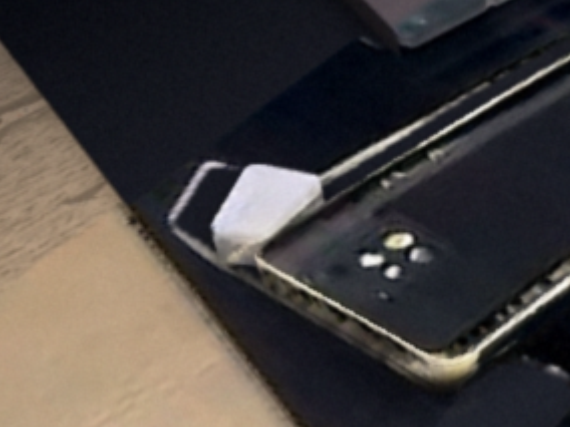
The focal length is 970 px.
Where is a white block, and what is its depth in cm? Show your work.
Position in the image: (265, 199)
Opposite edges: (216, 249), (300, 170)
Span in the image = √((300 - 216)² + (249 - 170)²) = 115 px
True span ≈ 3.9 cm
Depth = focal length × true span / span in the image = 970 × 3.9 / 115 = 32.9 cm
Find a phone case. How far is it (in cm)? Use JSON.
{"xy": [434, 241], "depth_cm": 30.0}
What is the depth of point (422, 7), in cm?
39.8
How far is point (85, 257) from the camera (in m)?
0.333
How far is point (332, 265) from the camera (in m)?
0.298
